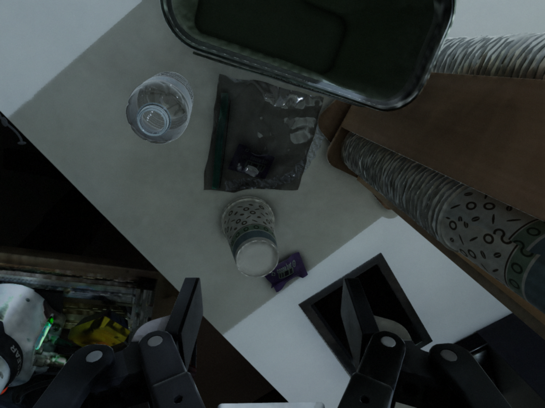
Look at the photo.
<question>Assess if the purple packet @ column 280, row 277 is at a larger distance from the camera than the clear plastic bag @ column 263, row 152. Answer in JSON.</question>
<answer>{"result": true}</answer>
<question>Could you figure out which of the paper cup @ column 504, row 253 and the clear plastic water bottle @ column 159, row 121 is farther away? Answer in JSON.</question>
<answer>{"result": "clear plastic water bottle"}</answer>
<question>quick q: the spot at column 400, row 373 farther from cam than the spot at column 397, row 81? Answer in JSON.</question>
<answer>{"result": false}</answer>
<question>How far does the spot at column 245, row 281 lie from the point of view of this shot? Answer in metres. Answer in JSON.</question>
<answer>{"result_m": 0.649}</answer>
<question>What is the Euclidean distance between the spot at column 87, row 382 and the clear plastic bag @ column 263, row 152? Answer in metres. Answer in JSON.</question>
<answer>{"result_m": 0.447}</answer>
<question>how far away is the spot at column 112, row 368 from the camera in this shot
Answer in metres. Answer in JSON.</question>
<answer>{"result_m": 0.122}</answer>
